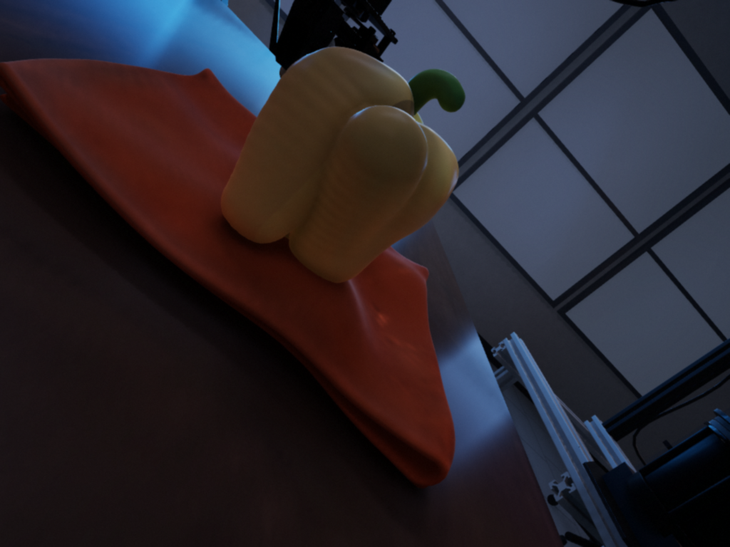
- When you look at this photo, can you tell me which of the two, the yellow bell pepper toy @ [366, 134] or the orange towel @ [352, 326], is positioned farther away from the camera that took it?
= orange towel
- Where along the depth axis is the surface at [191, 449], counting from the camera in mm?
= 79
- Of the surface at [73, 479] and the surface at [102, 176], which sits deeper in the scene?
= surface at [102, 176]
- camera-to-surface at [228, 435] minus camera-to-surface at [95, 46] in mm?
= -86
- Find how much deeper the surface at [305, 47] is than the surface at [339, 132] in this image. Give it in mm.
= 179
